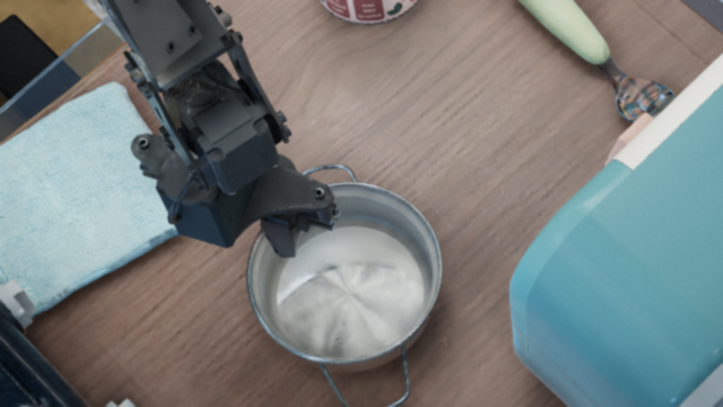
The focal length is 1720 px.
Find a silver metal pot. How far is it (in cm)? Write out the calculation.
Pixel: (389, 250)
Opposite edges: (300, 359), (414, 205)
Size in pixels = sqrt((414 - 300)**2 + (359 - 205)**2) = 192 px
True size ~ 10.0 cm
Depth = focal length * true size / size in pixels = 1720 * 10.0 / 192 = 89.6 cm
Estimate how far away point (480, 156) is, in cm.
92.5
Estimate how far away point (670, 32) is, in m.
0.947
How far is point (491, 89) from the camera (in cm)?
94.2
